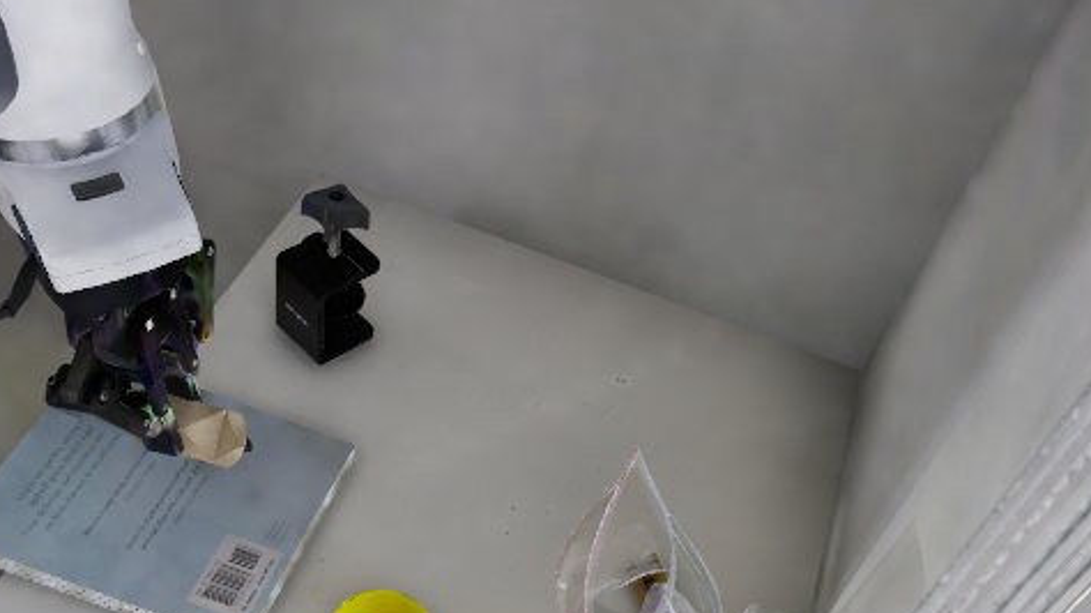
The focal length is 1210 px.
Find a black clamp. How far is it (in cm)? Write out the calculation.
Position in the image: (309, 307)
Edges: (276, 275), (369, 275)
Span in pixels = 369 - 276 = 93 px
Real span ~ 6.2 cm
Distance = focal length * real span / span in pixels = 1210 * 6.2 / 93 = 80.7 cm
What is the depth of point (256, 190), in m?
0.99
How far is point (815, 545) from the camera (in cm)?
83.0
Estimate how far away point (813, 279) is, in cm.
90.0
